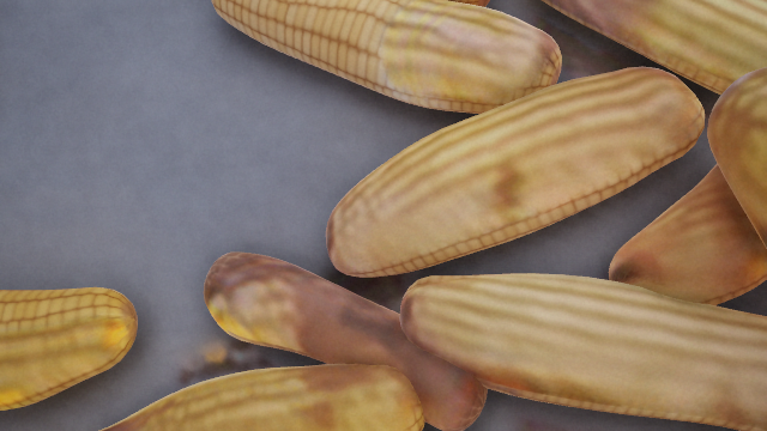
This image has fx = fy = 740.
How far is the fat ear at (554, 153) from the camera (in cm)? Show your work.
Actual size ≈ 16.2 cm
Opposite edges: (326, 243), (697, 98)
Size in the image = sqrt((697 - 326)^2 + (243 - 98)^2) = 398 px
Distance = focal length * actual size / size in the image = 740 * 16.2 / 398 = 30.1 cm
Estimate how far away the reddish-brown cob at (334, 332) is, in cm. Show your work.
Actual size ≈ 13.0 cm
Opposite edges: (206, 275), (485, 399)
Size in the image = sqrt((485 - 206)^2 + (399 - 275)^2) = 305 px
Distance = focal length * actual size / size in the image = 740 * 13.0 / 305 = 31.5 cm
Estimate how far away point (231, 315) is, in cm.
31.5
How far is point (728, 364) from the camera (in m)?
0.272
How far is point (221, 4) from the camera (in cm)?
34.9
